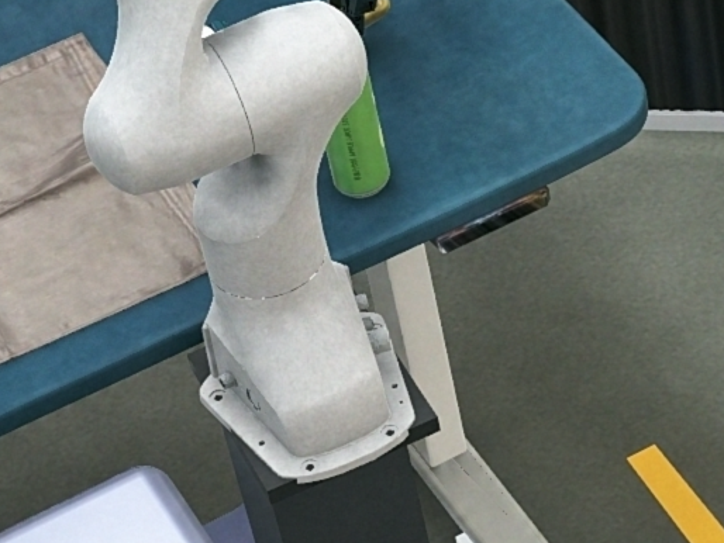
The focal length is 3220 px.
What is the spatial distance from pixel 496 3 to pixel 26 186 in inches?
20.73

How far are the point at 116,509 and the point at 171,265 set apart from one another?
34.1cm

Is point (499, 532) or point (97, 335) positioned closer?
point (97, 335)

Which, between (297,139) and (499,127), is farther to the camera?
(499,127)

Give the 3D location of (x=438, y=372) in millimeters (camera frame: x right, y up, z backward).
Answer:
(90, -118, -3764)

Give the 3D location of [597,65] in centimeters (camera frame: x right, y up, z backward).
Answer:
(23.9, 20.9, -326.3)

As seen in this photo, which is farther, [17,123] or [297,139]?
[17,123]

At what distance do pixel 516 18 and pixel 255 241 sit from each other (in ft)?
2.011

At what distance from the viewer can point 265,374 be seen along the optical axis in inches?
113.98

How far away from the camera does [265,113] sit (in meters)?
2.744

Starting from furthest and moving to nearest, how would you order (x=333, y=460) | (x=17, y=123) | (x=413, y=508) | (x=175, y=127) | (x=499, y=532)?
(x=499, y=532) > (x=17, y=123) > (x=413, y=508) > (x=333, y=460) > (x=175, y=127)

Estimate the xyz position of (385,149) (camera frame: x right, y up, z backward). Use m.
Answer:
(0.023, 0.120, -3.167)

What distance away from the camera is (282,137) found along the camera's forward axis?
2.769 meters

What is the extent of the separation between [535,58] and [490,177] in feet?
0.590

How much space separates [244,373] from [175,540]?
170 millimetres

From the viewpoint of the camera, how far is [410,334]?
3704mm

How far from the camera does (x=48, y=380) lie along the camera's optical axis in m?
3.067

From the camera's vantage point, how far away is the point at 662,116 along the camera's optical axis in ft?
13.791

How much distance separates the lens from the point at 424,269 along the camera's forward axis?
11.987ft

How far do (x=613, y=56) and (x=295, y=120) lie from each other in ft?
1.974

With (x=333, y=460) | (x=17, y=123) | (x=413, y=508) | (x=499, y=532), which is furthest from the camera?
(x=499, y=532)

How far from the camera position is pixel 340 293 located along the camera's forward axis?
115.07 inches

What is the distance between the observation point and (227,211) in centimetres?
283.2
